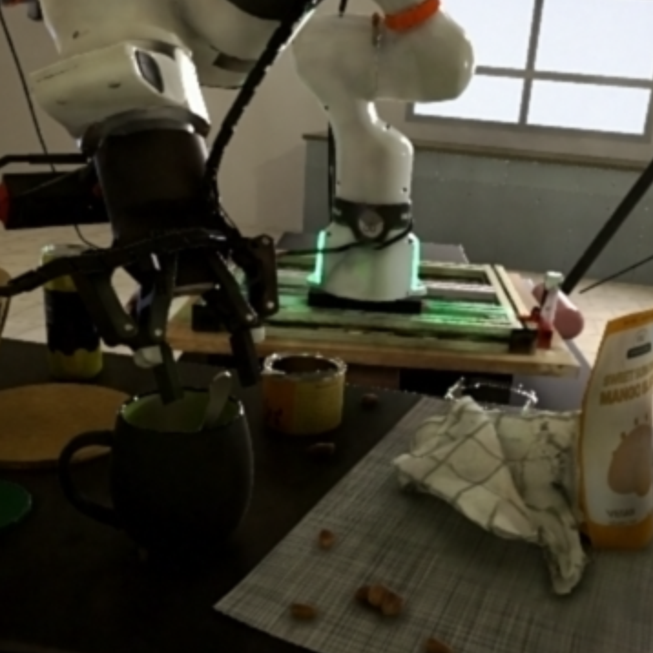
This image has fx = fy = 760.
(1) What depth does the camera see the food tub located at (316, 400) at? Give it in centimetres.
Solution: 76.6
(2) Roughly how far is the food tub located at (316, 400) from the checked white cloth located at (509, 491) in the actual scene? Give it in centimetres.
Solution: 23.6
(3) How much distance separates the camera from the orange food pouch located at (628, 431)? Give it in centimetres.
Solution: 58.9
(4) What distance separates the checked white cloth located at (509, 491) from the camera? Give it in centimetres.
Solution: 60.0
(5) What's the range from the camera to the cup located at (199, 511)? Give it in centimetres.
Solution: 53.2
(6) Depth to point (526, 367), please. Give it in centimetres.
Solution: 108.4
(7) I'd like the distance from the camera to point (378, 68). Give it in centimetres.
Solution: 104.2
(8) the depth at point (84, 126)? Give it in centimetres.
Solution: 50.2
